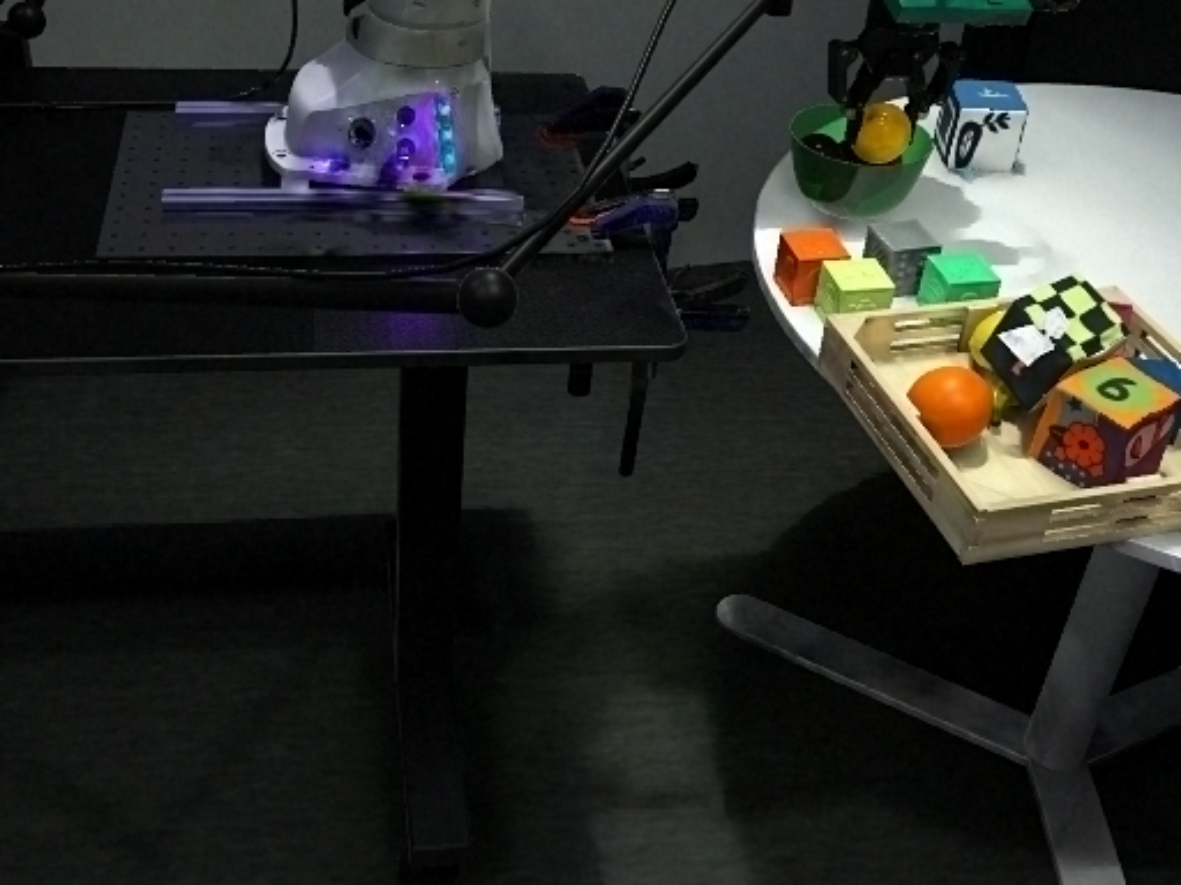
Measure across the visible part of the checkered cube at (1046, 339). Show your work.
Real size ≈ 10.8 cm
Edge pixels: (996, 375), (1104, 298)
Size in the image = √((1104 - 996)² + (375 - 298)²) = 133 px
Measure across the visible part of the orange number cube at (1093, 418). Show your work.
Real size ≈ 10.8 cm
Edge pixels: (1049, 397), (1163, 453)
Size in the image = √((1163 - 1049)² + (453 - 397)²) = 127 px
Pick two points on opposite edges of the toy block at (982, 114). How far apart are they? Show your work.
Real size ≈ 11.1 cm
Edge pixels: (970, 172), (990, 81)
Size in the image = √((990 - 970)² + (172 - 81)²) = 93 px
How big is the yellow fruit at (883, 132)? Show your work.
Real size ≈ 6.2 cm
Edge pixels: (874, 163), (893, 103)
Size in the image = √((893 - 874)² + (163 - 103)²) = 63 px
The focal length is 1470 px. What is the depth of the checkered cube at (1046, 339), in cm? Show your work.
Distance = focal length · real size / size in the image = 1470 · 10.8 / 133 = 119.4 cm
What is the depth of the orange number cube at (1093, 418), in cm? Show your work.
Distance = focal length · real size / size in the image = 1470 · 10.8 / 127 = 125.0 cm
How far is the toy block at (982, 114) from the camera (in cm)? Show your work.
Distance = focal length · real size / size in the image = 1470 · 11.1 / 93 = 175.5 cm
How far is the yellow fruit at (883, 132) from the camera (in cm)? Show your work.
Distance = focal length · real size / size in the image = 1470 · 6.2 / 63 = 144.7 cm
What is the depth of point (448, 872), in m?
1.698
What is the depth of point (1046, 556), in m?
2.295
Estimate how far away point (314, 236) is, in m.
1.329
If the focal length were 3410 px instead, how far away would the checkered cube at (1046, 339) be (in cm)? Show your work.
Distance = focal length · real size / size in the image = 3410 · 10.8 / 133 = 276.9 cm
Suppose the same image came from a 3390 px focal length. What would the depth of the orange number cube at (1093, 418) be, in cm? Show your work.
Distance = focal length · real size / size in the image = 3390 · 10.8 / 127 = 288.3 cm
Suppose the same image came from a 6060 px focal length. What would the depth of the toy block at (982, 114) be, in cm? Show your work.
Distance = focal length · real size / size in the image = 6060 · 11.1 / 93 = 723.3 cm
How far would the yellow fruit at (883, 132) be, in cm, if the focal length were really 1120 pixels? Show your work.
Distance = focal length · real size / size in the image = 1120 · 6.2 / 63 = 110.2 cm
